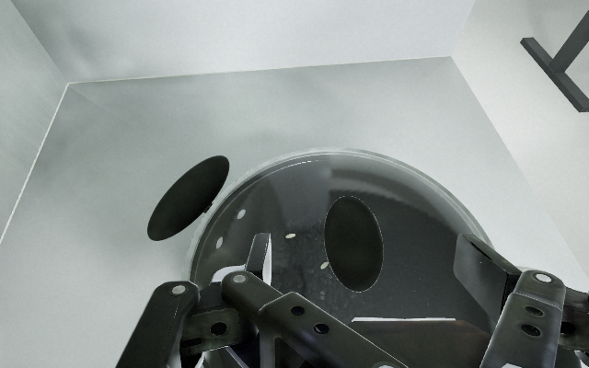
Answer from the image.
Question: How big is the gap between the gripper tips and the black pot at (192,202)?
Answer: 0.163 metres

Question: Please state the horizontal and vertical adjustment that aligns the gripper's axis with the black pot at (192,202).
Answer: left 0.119 metres, then down 0.018 metres

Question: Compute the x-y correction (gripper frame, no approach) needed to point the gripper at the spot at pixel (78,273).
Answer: left 0.264 metres, then down 0.115 metres

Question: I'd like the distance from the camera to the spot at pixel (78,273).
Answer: 0.353 metres

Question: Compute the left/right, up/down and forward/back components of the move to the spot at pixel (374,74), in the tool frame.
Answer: right 0.095 metres, then up 0.098 metres, then forward 0.410 metres

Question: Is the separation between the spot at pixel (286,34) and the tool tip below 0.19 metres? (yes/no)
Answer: no

